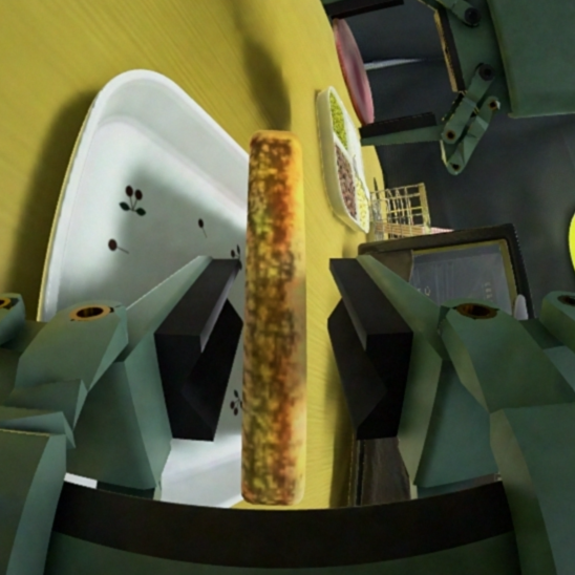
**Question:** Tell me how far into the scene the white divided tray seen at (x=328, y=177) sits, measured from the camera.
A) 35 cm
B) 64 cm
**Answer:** A

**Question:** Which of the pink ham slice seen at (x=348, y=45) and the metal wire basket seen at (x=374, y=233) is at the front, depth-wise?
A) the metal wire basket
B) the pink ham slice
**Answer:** B

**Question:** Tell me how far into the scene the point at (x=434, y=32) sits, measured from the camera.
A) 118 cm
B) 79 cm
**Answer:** B

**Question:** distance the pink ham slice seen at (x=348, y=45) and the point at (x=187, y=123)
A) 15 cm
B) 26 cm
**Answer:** A

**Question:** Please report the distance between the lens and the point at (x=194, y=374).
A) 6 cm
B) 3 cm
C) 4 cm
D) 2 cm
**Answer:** A

